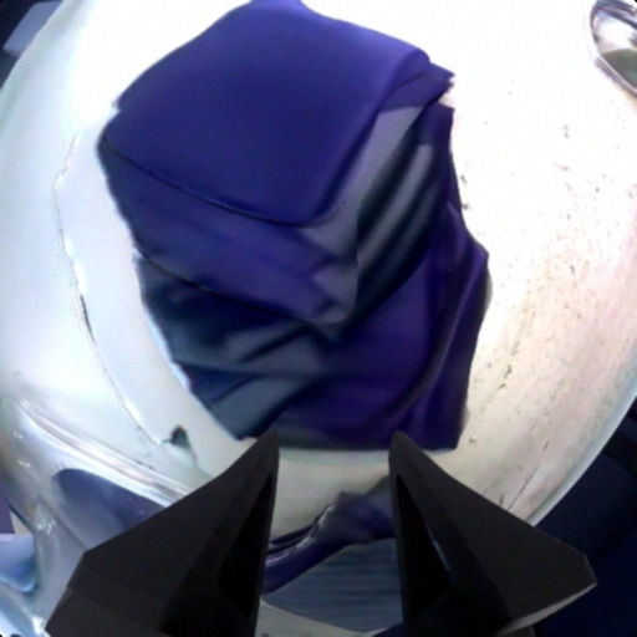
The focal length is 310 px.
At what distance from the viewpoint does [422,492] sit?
0.063 m

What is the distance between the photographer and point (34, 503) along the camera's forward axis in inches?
10.28

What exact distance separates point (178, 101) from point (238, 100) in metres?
0.043

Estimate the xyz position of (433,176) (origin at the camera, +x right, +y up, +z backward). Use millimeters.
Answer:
(61, 75, -144)

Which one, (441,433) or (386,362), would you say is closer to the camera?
(386,362)

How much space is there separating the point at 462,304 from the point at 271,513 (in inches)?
6.69

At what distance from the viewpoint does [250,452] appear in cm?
8.0

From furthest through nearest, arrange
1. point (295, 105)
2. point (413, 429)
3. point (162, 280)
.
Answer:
point (413, 429)
point (162, 280)
point (295, 105)

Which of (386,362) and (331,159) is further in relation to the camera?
(386,362)

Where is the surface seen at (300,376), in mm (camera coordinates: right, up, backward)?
(-10, -34, -177)

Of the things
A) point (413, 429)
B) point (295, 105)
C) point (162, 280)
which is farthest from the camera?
point (413, 429)

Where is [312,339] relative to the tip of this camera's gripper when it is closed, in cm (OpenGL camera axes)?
(-0.9, 3.3, -6.3)

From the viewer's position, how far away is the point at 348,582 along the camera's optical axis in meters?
0.197

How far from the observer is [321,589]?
0.199 m

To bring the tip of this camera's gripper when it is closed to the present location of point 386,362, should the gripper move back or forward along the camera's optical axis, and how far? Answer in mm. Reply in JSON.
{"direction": "forward", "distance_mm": 68}

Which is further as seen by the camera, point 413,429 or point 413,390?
point 413,429

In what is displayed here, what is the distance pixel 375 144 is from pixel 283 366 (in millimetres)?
129

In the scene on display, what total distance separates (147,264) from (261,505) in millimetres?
146

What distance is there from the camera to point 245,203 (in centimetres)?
13.7

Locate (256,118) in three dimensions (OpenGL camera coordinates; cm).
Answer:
(-3.1, 10.1, -13.2)

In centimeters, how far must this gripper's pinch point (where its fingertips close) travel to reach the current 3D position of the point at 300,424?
9.9

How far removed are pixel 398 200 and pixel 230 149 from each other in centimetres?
8.8

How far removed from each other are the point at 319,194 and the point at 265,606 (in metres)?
0.445

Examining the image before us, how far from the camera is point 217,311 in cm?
16.5

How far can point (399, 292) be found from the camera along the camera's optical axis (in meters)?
0.167

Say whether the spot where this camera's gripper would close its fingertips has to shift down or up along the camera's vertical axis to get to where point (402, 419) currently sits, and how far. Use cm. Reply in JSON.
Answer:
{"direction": "down", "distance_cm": 2.8}

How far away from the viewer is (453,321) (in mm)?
188
